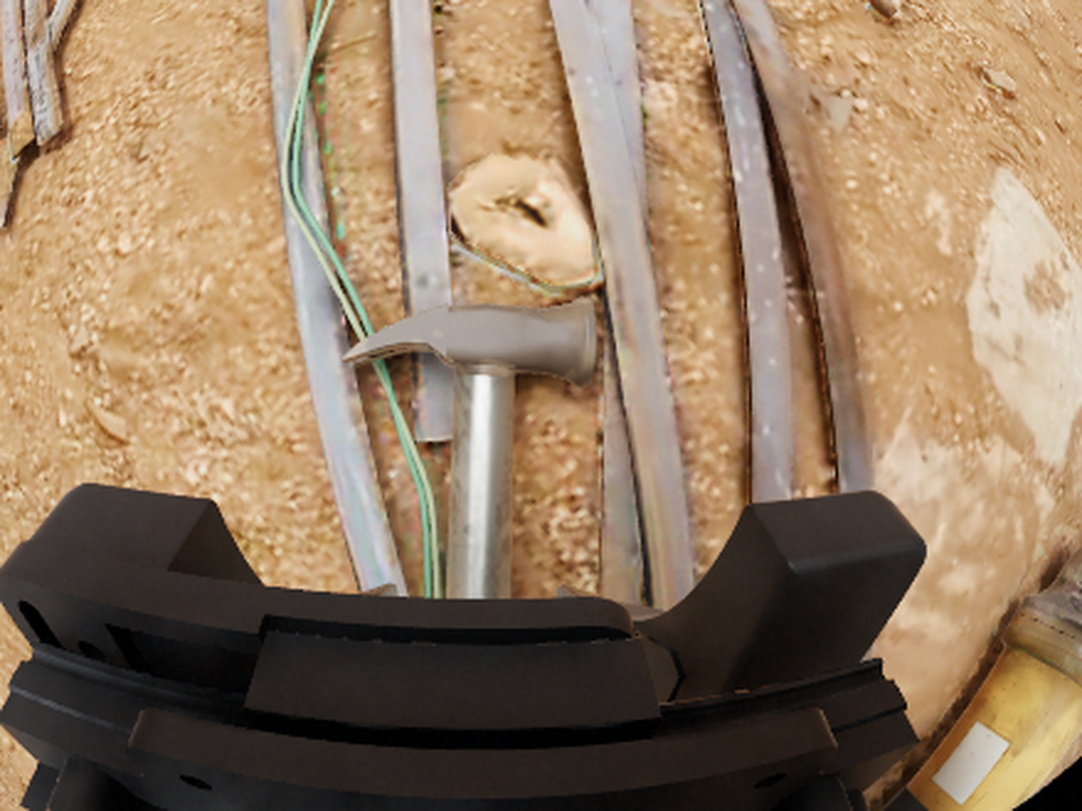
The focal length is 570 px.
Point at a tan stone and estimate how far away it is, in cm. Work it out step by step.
Location: (536, 223)
Edges: (448, 182), (591, 250)
Size in the image = sqrt((591 - 448)^2 + (250 - 182)^2) = 158 px
Real size ≈ 6.0 cm
Distance = focal length * real size / size in the image = 570 * 6.0 / 158 = 21.6 cm
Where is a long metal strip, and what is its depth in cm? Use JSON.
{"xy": [767, 447], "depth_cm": 20.4}
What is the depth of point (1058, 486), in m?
0.200
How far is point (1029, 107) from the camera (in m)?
0.239
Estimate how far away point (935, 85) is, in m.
0.237
